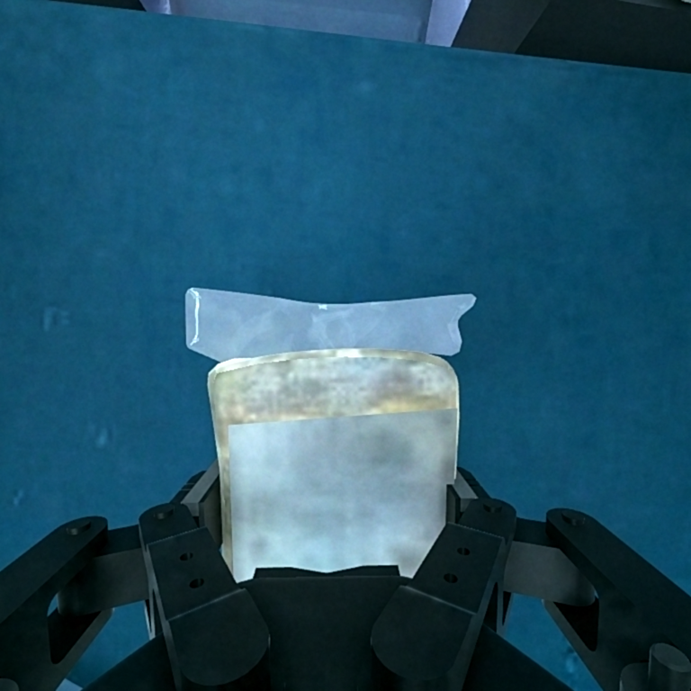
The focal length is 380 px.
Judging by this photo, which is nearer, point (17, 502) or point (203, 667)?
point (203, 667)

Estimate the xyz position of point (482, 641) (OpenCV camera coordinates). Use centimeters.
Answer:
(2.3, 4.9, 6.3)

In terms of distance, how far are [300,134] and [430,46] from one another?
0.271ft

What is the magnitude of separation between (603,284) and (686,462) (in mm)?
117

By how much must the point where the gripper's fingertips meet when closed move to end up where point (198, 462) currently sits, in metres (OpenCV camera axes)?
(-0.078, 0.014, 0.067)

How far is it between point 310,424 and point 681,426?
0.766 ft

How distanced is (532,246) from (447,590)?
194 millimetres

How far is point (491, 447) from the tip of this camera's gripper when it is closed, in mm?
115

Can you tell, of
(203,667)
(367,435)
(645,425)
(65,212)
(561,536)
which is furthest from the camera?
(645,425)

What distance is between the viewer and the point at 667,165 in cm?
21.0

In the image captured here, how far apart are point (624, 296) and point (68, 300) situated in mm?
306

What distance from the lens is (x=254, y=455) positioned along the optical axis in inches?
4.60

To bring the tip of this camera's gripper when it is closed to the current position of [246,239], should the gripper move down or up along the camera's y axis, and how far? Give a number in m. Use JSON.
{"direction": "up", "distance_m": 0.109}

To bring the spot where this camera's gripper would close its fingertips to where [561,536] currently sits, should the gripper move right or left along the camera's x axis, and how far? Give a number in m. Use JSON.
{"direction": "right", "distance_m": 0.057}

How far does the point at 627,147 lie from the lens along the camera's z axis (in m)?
0.21

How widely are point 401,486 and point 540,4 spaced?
0.912 feet

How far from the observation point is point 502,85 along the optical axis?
0.668ft

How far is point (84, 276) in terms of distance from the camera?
206 mm

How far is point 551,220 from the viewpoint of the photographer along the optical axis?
0.21 m

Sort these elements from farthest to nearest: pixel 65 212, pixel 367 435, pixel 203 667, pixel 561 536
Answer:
1. pixel 65 212
2. pixel 367 435
3. pixel 561 536
4. pixel 203 667

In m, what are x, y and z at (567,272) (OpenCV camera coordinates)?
(0.123, -0.041, 0.213)

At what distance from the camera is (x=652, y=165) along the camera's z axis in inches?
8.26

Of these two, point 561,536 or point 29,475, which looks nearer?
point 561,536

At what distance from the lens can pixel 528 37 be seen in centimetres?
23.7

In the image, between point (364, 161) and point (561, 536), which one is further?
point (364, 161)

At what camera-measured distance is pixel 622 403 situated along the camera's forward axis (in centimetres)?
22.1

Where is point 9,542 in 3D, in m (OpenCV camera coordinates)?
(-0.190, 0.111, 0.217)
